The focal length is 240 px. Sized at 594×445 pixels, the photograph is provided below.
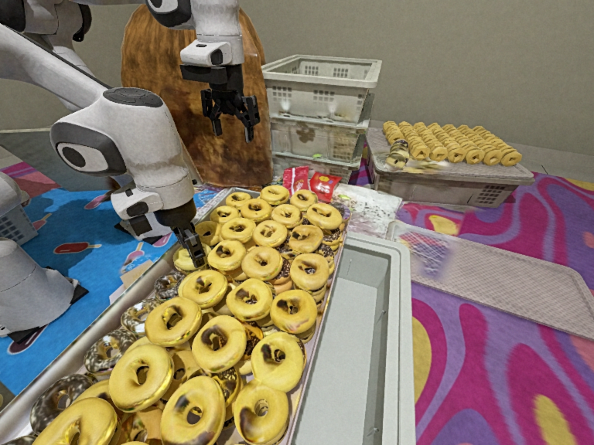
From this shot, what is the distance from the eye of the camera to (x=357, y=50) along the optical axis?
1562mm

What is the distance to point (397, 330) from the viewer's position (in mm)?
498

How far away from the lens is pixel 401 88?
157.7cm

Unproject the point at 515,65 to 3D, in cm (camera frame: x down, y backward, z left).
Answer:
(-84.3, -129.7, -117.0)

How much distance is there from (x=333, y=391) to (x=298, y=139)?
0.910m

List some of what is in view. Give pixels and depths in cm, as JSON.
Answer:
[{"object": "donuts", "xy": [452, 150], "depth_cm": 103.6}, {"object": "donut", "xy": [127, 402], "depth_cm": 30.3}, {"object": "crate lid", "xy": [477, 281], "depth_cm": 78.5}]

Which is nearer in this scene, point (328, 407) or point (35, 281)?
point (328, 407)

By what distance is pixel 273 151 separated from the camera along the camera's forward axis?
3.669ft

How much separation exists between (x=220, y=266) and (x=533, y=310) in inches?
35.12

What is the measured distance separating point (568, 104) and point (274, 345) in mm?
1935

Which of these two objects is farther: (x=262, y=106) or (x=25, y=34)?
(x=262, y=106)

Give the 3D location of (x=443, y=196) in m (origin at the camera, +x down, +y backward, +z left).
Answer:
(-0.117, -1.098, -0.664)

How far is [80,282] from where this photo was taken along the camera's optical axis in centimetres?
74.2

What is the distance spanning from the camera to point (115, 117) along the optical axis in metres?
0.326

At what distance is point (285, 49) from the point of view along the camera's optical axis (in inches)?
68.53

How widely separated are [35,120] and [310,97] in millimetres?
1675

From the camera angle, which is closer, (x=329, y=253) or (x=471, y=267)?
(x=329, y=253)

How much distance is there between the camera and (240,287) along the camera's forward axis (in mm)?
430
